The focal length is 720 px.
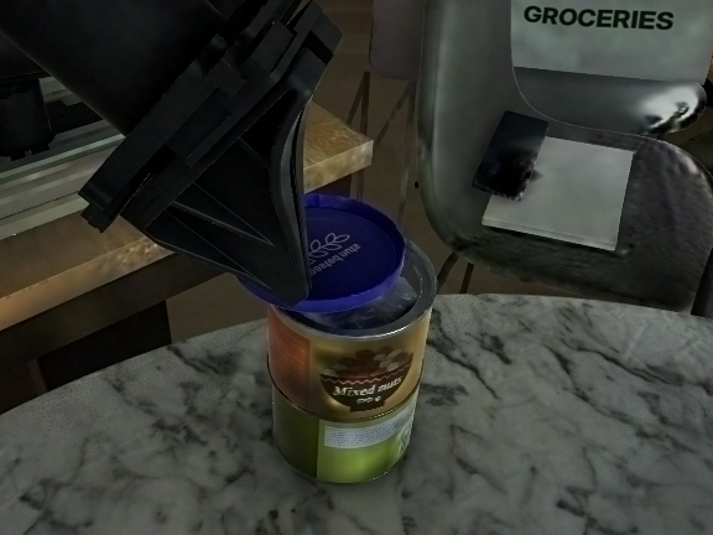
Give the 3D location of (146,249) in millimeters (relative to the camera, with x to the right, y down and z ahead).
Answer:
(-181, -15, 620)

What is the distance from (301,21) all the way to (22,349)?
0.47m

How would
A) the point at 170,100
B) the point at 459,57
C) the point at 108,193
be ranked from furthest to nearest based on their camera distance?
the point at 459,57 → the point at 108,193 → the point at 170,100

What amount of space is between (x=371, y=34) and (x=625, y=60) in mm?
511

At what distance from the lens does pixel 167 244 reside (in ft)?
0.94

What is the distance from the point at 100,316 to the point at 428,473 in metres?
0.36

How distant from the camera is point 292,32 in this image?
9.41 inches

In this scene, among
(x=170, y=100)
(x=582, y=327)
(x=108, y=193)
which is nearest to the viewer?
(x=170, y=100)

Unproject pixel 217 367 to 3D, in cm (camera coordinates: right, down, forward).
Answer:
(-9.1, 6.5, 47.1)

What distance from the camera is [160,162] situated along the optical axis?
0.980 ft

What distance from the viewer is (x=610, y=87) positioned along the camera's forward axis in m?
1.46

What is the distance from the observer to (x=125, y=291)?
25.41 inches

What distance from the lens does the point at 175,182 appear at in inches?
10.35

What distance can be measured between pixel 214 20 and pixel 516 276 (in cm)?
82.9

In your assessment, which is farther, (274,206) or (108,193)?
(274,206)

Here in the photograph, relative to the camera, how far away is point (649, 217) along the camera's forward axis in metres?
1.16

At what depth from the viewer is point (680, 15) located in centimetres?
138.0

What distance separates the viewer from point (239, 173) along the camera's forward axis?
27.7cm

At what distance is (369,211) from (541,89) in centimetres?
115.2

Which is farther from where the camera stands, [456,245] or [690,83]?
[690,83]

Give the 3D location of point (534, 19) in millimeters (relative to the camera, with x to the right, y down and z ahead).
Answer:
(344, -481, 1402)

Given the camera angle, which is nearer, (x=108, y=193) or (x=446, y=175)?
(x=108, y=193)

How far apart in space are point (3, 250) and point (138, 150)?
0.41 metres
